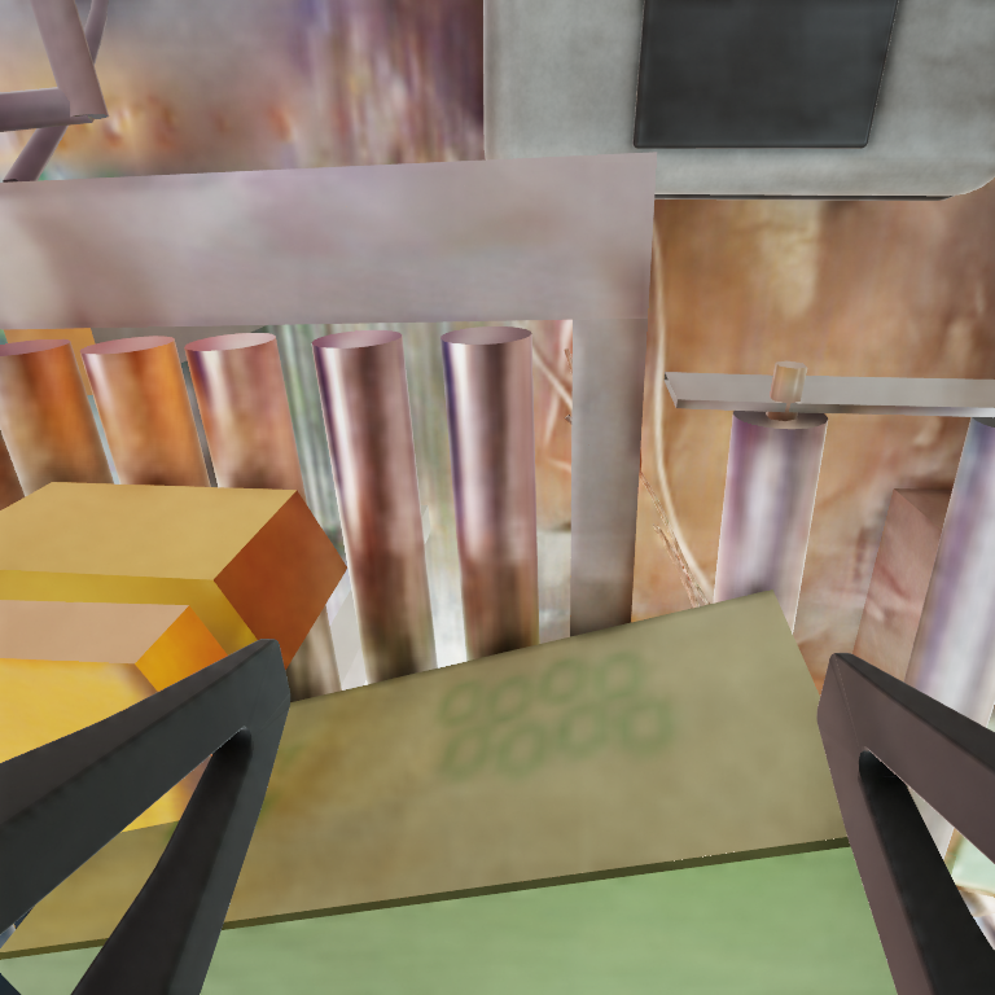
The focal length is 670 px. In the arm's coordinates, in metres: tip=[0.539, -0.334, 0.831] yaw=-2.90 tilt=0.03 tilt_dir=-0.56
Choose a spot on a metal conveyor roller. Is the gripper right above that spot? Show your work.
Metal conveyor roller: pixel (393, 595)
Where the gripper would land: (568, 238)
Offset right in the picture ~ -0.057 m
Offset up in the picture ~ -0.056 m
Picture right, in the arm's axes = (cos(yaw), sin(yaw)) = (cos(-2.90), sin(-2.90)) = (-0.971, -0.239)
Picture up, in the arm's axes = (-sin(yaw), cos(yaw)) = (0.239, -0.971)
Move = offset right * picture right + offset up * picture up = -0.057 * (-0.971, -0.239) + (-0.056) * (0.239, -0.971) = (0.042, 0.068) m
Goal = tip + move = (0.539, -0.334) + (0.042, 0.068) = (0.581, -0.266) m
Length of the move = sqrt(0.042**2 + 0.068**2) = 0.080 m
Lined up (within 0.02 m)? 0.080 >= 0.02, so no
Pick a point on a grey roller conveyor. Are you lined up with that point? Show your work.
Grey roller conveyor: pixel (800, 389)
Where the gripper would land: (568, 238)
Offset right in the picture ~ 0.070 m
Offset up in the picture ~ 0.016 m (as if seen from straight overhead; perspective puts the point's pixel below the landing spot)
Picture right, in the arm's axes = (cos(yaw), sin(yaw)) = (cos(-2.90), sin(-2.90)) = (-0.971, -0.239)
Picture up, in the arm's axes = (-sin(yaw), cos(yaw)) = (0.239, -0.971)
Move = offset right * picture right + offset up * picture up = 0.070 * (-0.971, -0.239) + 0.016 * (0.239, -0.971) = (-0.064, -0.032) m
Goal = tip + move = (0.539, -0.334) + (-0.064, -0.032) = (0.475, -0.366) m
Length of the move = sqrt((-0.064)**2 + (-0.032)**2) = 0.072 m
Lined up (within 0.02 m)? 0.072 >= 0.02, so no
